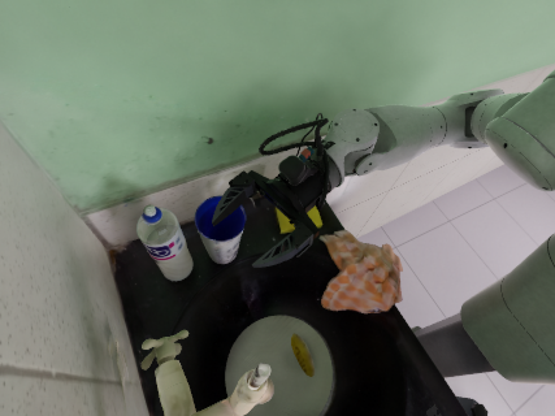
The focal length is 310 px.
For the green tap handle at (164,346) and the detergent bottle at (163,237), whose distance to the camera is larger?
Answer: The detergent bottle
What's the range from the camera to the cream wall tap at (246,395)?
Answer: 294 millimeters
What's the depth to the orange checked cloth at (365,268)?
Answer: 690 millimeters
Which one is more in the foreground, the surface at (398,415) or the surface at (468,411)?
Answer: The surface at (398,415)
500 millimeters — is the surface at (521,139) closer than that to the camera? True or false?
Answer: True
